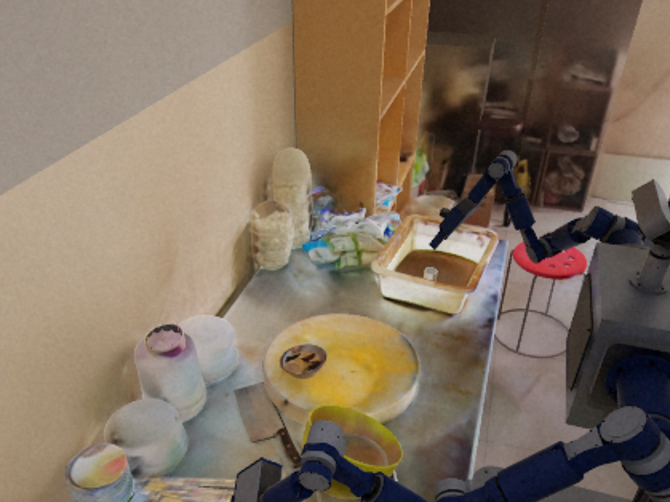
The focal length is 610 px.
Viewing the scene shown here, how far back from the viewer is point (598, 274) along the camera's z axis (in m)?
1.209

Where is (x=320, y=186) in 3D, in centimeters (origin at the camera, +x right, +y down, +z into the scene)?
(-6.0, -24.6, 242.1)

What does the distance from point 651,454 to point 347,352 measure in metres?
0.887

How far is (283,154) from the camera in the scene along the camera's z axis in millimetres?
2108

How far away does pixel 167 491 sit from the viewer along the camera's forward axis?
130.6cm

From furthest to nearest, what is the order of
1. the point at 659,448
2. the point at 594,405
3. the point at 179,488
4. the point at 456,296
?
1. the point at 456,296
2. the point at 179,488
3. the point at 594,405
4. the point at 659,448

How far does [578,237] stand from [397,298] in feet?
1.901

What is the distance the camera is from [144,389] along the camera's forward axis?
4.804 feet

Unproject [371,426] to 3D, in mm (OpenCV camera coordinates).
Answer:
(81, 393, 1349)

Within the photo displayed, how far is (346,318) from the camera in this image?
5.893ft

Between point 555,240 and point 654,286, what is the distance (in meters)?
0.566

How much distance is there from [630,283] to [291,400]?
31.58 inches

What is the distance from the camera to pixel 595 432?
3.042 ft

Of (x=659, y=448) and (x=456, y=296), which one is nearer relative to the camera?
(x=659, y=448)

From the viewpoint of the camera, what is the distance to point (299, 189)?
2137 millimetres

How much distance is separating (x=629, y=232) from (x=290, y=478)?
101.4 cm

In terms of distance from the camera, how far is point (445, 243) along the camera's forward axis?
2.195 meters

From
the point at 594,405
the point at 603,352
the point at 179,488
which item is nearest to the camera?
the point at 603,352

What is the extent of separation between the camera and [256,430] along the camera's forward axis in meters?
1.481

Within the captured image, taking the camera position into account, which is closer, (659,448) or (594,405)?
(659,448)

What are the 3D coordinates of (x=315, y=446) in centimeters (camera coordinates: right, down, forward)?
(-2.9, 29.1, 88.8)

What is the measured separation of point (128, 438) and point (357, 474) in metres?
0.663

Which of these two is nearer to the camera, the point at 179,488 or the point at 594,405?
the point at 594,405
